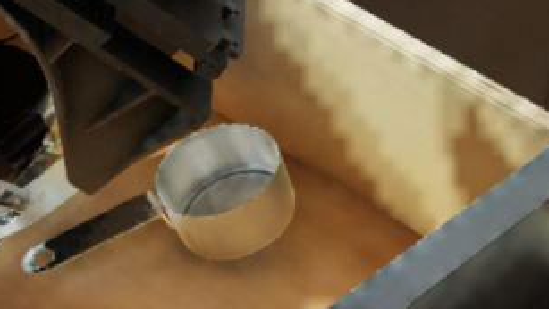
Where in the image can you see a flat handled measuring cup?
(226, 197)

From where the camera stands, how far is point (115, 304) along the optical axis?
0.871m

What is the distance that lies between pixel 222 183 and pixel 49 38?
0.185 m

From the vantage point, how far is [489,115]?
33.75 inches

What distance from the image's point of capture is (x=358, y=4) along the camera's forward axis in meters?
1.207

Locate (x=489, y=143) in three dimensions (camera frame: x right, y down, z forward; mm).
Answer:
(90, -4, 865)

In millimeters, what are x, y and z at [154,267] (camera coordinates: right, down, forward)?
(-52, 48, 892)

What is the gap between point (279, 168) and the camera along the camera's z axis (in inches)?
34.69

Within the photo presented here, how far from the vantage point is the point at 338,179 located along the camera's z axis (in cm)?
94.4

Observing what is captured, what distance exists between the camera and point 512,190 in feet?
2.504

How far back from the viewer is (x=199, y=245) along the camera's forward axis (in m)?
0.889

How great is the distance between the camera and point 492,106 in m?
0.853
